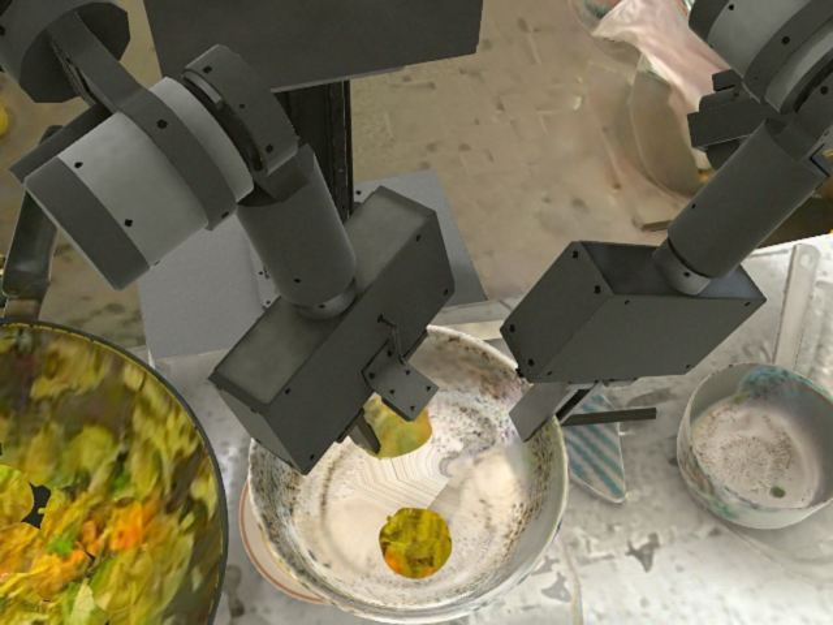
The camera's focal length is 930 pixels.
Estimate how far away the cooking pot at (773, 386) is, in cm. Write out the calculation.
True span ~ 11.8 cm
Opposite edges: (697, 386), (821, 386)
Span in the image = 821 - 697 = 124 px
Distance = focal length * true span / span in the image = 930 * 11.8 / 124 = 88.5 cm
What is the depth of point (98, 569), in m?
0.64
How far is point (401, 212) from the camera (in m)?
0.55
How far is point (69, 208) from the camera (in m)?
0.36
